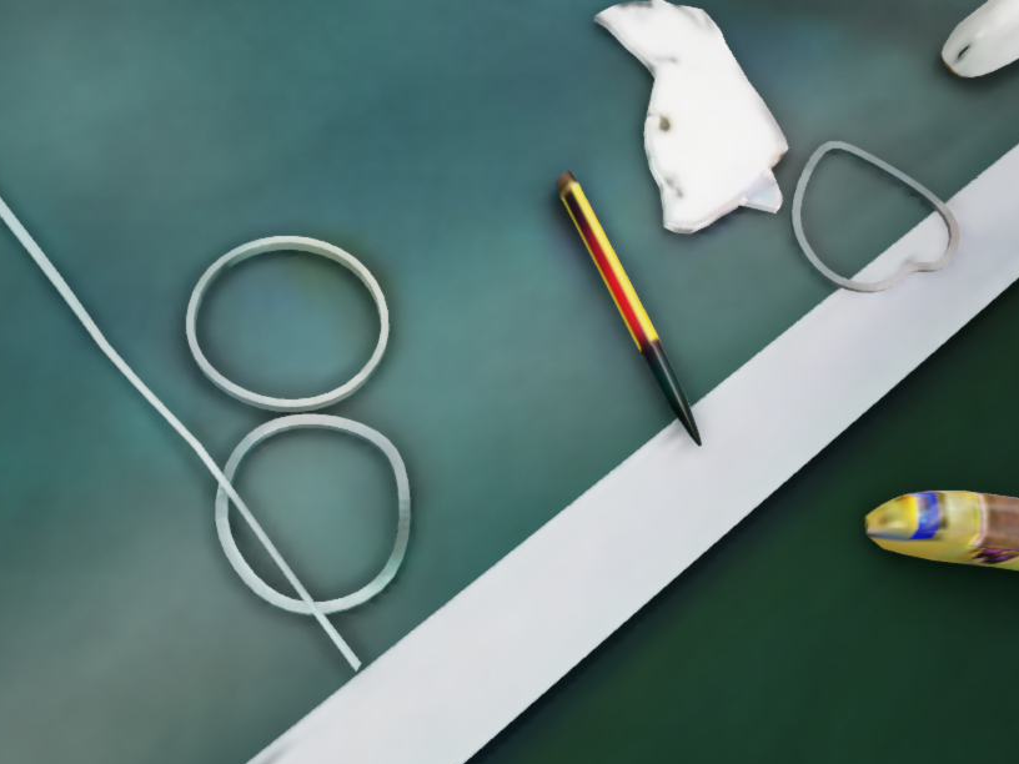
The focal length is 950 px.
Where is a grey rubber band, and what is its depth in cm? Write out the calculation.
Location: (915, 187)
Endpoints: (795, 185), (937, 270)
Size in the image = √((937 − 795)² + (270 − 185)²) = 165 px
Physical size ≈ 7.6 cm
Depth = focal length × physical size ÷ size in the image = 950 × 7.6 ÷ 165 = 43.8 cm
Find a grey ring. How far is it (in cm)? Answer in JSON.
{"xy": [386, 443], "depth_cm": 38.4}
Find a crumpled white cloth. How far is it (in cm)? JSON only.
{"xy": [728, 145], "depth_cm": 45.4}
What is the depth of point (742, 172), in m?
0.449
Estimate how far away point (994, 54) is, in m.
0.474
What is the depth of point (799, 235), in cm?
44.3
